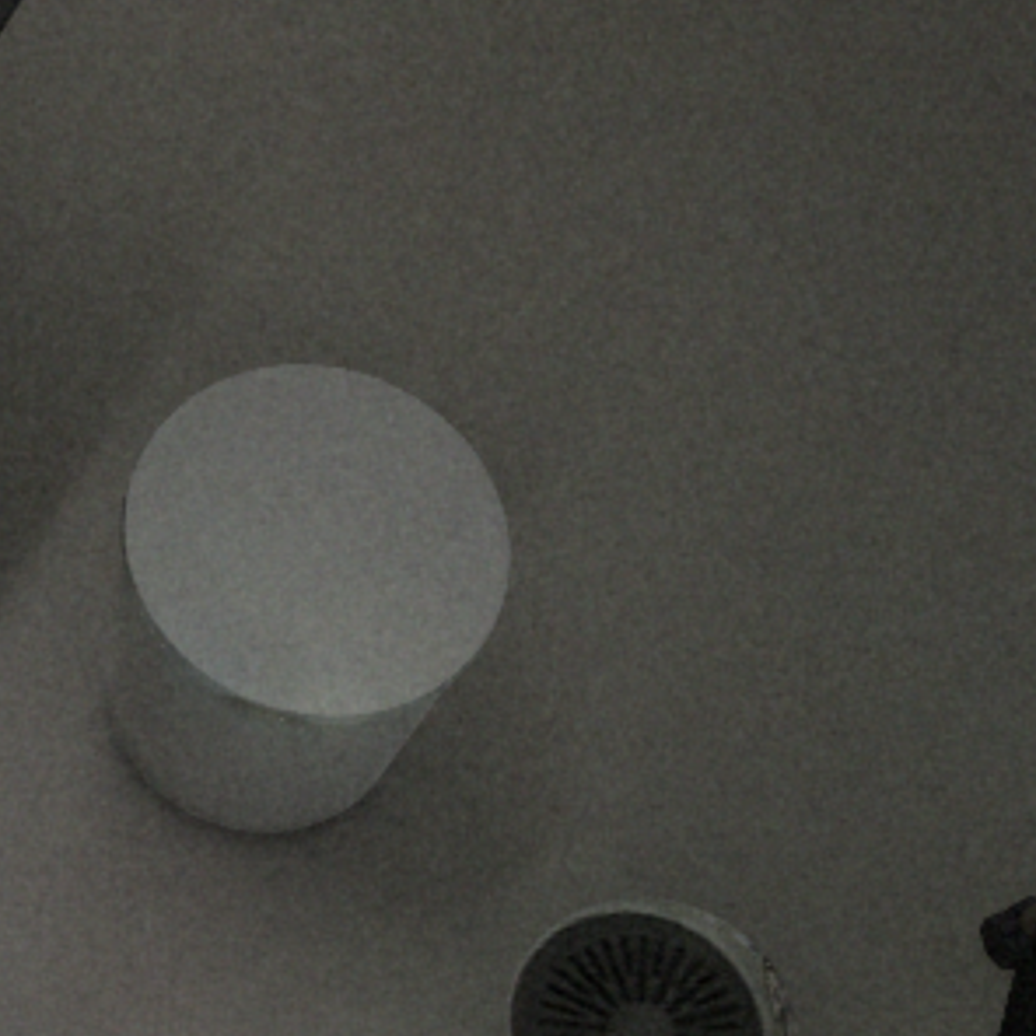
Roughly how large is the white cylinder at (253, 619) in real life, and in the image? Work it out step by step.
Real span: about 42.4 cm
Endpoints: (136, 767), (426, 404)
Span in pixels = sqrt((426 - 136)^2 + (767 - 404)^2) = 465 px
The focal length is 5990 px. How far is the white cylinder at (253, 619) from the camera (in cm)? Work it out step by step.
Distance from the camera = focal length * real span / span in pixels = 5990 * 42.4 / 465 = 546.2 cm
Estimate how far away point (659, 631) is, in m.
5.45
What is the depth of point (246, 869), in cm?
531.1
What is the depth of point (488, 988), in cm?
529.4
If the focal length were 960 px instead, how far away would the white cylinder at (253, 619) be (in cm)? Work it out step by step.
Distance from the camera = focal length * real span / span in pixels = 960 * 42.4 / 465 = 87.5 cm
